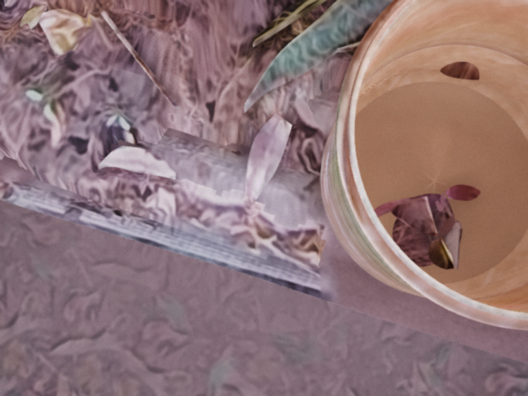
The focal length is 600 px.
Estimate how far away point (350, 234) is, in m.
0.376
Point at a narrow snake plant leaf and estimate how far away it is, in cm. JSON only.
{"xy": [290, 14], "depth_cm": 45.4}
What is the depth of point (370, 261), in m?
0.381
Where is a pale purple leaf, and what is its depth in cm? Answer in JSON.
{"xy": [265, 153], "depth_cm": 47.3}
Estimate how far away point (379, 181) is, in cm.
46.9
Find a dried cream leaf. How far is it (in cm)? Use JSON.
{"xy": [62, 31], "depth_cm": 46.5}
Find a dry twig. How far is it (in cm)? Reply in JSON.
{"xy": [154, 77], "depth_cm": 46.0}
